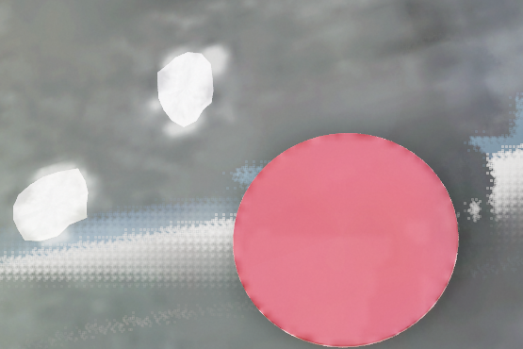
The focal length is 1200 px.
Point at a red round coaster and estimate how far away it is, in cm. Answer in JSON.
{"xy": [300, 228], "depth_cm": 49.0}
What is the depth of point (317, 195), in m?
0.493
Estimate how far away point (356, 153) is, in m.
0.495
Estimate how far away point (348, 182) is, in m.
0.492
